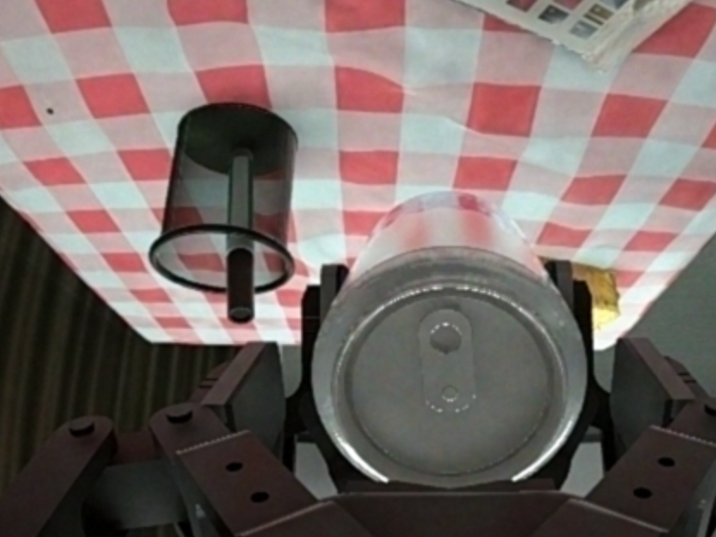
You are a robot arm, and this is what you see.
Which one is less deep in the scene, point (92, 212) or the black mesh pen holder at (231, 145)?
the black mesh pen holder at (231, 145)
quick q: the black cylinder at (243, 307) farther from cam than point (104, 152)?
no
Check whether point (138, 102) lies at a greater depth than point (197, 45).
yes
how far away is point (558, 188) from the camera in this shot
A rough figure will do. Write numbers in words.
forty-four centimetres
Say the depth of point (185, 334). A rough figure will do. Write numbers in words.
seventy-eight centimetres
Any idea how far the black mesh pen holder at (231, 145) is from the black cylinder at (243, 307)? A rough figure will do. Write numbers in words.
eleven centimetres
What depth would a depth sensor at the camera report for point (391, 128)? A rough figure will do. Write numbers in words.
forty centimetres
